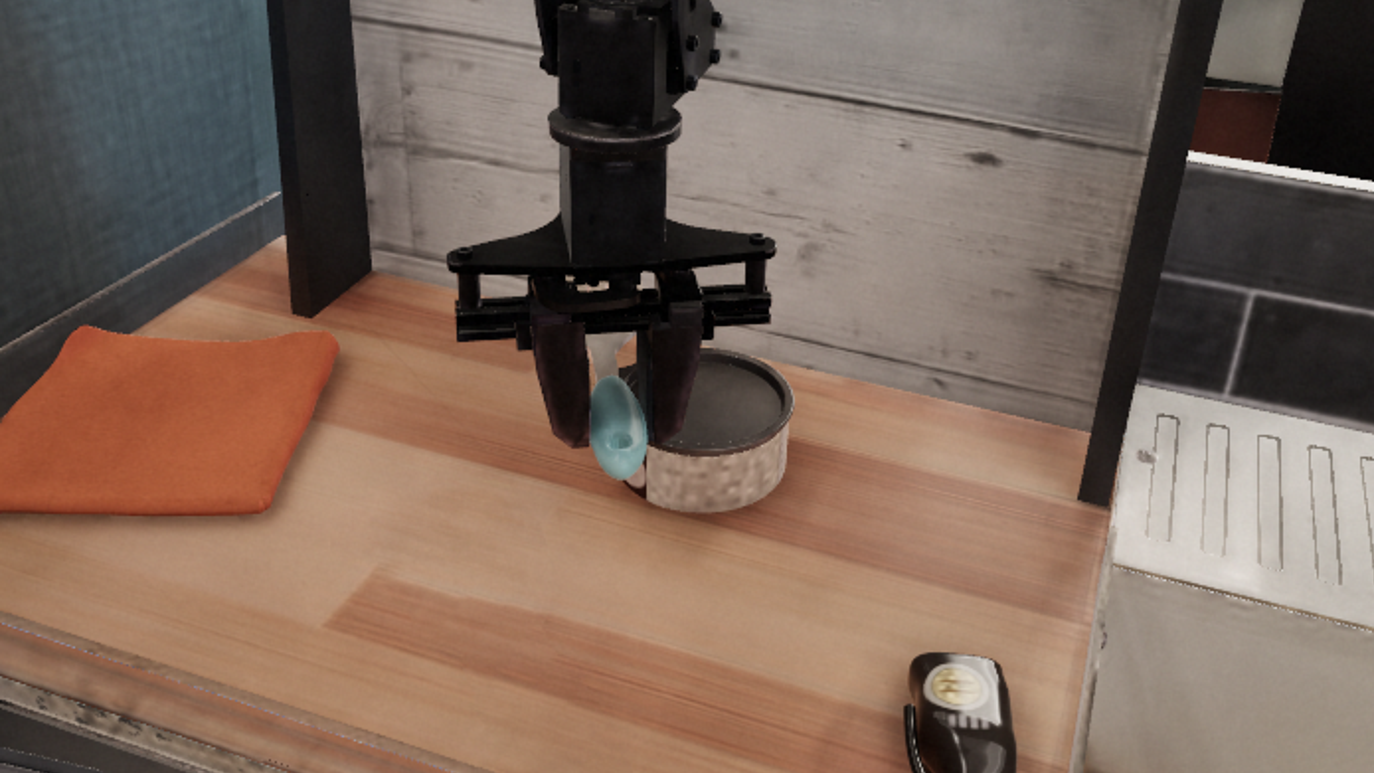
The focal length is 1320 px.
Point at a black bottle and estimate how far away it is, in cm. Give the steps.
Position in the image: (953, 734)
Edge pixels: (905, 740), (1015, 740)
Span in the image = 1015 - 905 = 110 px
Physical span: about 3.0 cm
Distance from the camera = focal length * physical span / span in the image = 1320 * 3.0 / 110 = 36.0 cm
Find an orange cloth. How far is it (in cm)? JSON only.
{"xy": [153, 420], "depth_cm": 48.8}
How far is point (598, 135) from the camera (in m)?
0.374
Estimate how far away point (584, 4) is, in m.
0.364
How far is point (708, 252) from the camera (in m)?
0.409
